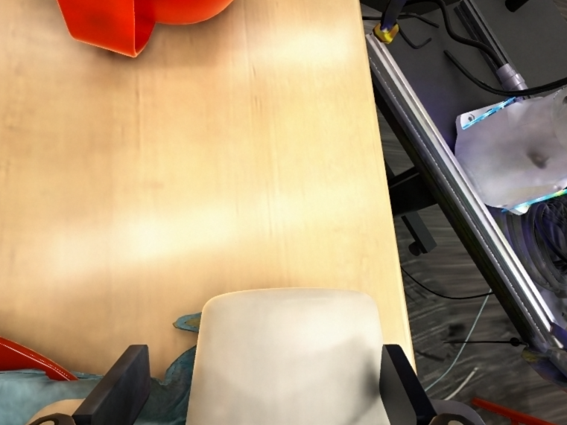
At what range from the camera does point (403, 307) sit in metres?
0.243

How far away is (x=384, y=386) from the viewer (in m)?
0.127

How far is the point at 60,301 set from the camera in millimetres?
178

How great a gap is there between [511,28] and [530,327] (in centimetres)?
56.7

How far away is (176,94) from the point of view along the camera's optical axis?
0.733ft

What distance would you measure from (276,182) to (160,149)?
72mm

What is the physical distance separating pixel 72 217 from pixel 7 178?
0.035 meters

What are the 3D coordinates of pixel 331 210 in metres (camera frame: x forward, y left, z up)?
(0.241, -0.032, 0.002)

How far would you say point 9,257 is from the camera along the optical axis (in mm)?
175

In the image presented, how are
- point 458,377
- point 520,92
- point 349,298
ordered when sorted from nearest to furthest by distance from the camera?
point 349,298, point 520,92, point 458,377

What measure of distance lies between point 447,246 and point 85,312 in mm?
1557

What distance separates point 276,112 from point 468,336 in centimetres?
150.7

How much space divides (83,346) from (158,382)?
4.0 cm

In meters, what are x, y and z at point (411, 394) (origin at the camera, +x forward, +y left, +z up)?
(0.103, -0.037, -0.052)

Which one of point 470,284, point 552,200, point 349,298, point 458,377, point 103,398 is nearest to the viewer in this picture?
point 103,398

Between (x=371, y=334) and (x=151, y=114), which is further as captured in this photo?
(x=151, y=114)

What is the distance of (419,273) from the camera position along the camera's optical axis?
143.1 cm

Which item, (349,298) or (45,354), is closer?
(349,298)

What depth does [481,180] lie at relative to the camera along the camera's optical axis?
52.4 cm

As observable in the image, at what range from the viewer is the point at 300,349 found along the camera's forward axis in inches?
5.04

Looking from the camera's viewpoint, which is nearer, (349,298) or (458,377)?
(349,298)

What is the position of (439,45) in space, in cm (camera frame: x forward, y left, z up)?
(62.0, -27.2, 29.1)

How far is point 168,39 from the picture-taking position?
0.230 m
